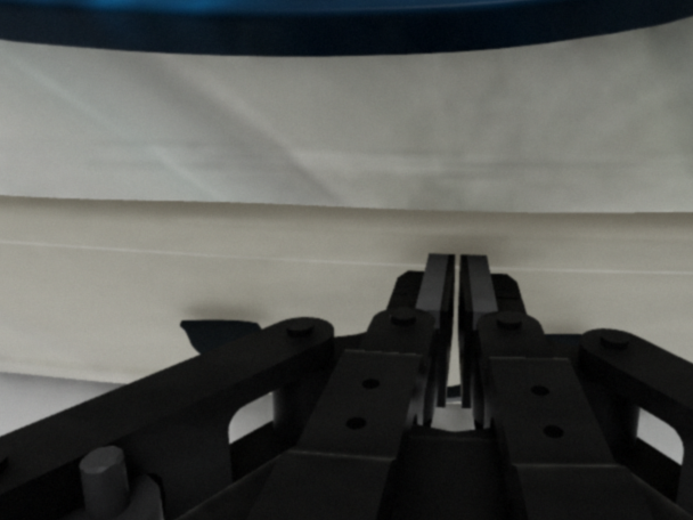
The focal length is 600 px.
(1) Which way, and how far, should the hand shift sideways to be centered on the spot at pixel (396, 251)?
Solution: Left by 0.6 inches.
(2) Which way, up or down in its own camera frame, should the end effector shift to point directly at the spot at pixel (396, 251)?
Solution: Up.
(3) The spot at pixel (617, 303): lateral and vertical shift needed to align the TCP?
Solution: Right by 1.9 inches; down by 0.5 inches.
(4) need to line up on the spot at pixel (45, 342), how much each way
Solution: Left by 6.5 inches; down by 2.1 inches.
